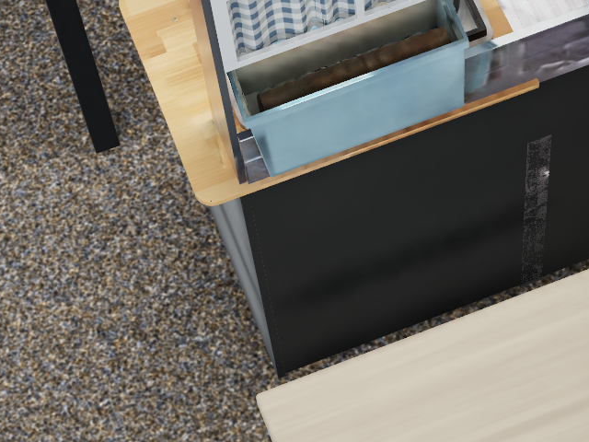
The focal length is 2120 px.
**Question:** Which is nearer to the camera, would you say: the spot at (x=207, y=219) or the spot at (x=497, y=111)? Use a full sentence.
**Answer:** Measured from the camera, the closer of the spot at (x=207, y=219) and the spot at (x=497, y=111) is the spot at (x=497, y=111).

**Question:** Of the spot at (x=100, y=111) and the spot at (x=363, y=111), which is a longer way from the camera? Use a full sentence.
**Answer:** Between the spot at (x=100, y=111) and the spot at (x=363, y=111), the one lying at greater depth is the spot at (x=100, y=111).

**Question:** How far does the spot at (x=292, y=296) lie from the point of view of this shot? Use a full sentence.
**Answer:** Measured from the camera, the spot at (x=292, y=296) is 8.2 feet away.

**Question:** Distance of the spot at (x=100, y=111) relative to the spot at (x=250, y=178)? Use a full sentence.
**Answer:** A straight line from the spot at (x=250, y=178) to the spot at (x=100, y=111) would be 2.0 feet long.

**Question:** Measure how far the spot at (x=363, y=111) and the spot at (x=292, y=296) are from each other. Use a full sentence.
**Answer:** The segment joining the spot at (x=363, y=111) and the spot at (x=292, y=296) has a length of 1.4 feet.

**Question:** At what distance from the camera does the spot at (x=250, y=178) appear? Use a full sentence.
**Answer:** Looking through the camera, the spot at (x=250, y=178) is about 7.3 feet away.

